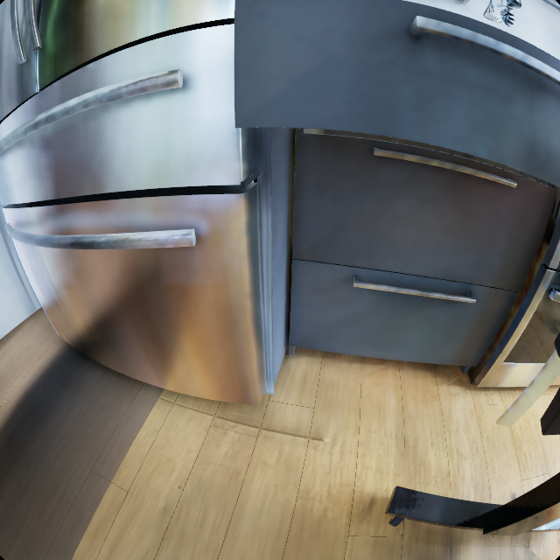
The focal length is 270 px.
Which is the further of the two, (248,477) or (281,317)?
(281,317)

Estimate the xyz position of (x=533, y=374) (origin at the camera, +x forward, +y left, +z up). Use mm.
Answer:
(616, -896, -336)

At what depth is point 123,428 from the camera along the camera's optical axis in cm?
62.4

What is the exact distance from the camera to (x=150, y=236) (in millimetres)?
379

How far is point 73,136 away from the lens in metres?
0.33

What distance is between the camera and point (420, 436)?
61.7 cm

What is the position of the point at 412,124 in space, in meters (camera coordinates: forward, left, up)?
(0.208, -0.127, 0.149)

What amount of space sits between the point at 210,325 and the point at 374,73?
490 millimetres

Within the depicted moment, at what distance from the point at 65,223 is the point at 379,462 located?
37.31 inches

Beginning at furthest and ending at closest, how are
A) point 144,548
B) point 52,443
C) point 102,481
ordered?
point 52,443 → point 102,481 → point 144,548

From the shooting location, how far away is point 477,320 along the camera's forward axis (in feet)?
2.08

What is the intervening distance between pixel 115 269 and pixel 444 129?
58.0 cm

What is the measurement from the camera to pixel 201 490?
0.51 metres

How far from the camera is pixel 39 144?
0.35 m

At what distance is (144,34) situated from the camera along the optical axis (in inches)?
9.41

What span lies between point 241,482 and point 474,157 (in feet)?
4.40

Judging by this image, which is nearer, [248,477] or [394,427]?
[248,477]
